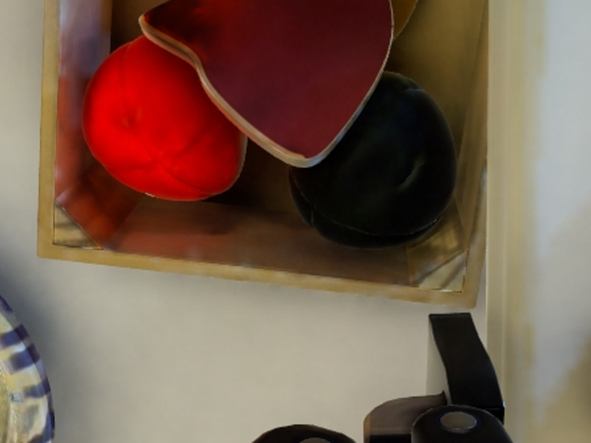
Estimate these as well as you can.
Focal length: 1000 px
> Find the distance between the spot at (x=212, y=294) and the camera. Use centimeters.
Roughly 37cm.
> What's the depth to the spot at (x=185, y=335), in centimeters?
Looks like 37cm.
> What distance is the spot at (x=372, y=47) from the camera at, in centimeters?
Looks like 28cm.
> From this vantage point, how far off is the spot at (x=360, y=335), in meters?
It's 0.37m away.
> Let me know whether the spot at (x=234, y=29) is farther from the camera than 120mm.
yes
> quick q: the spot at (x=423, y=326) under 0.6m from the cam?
yes
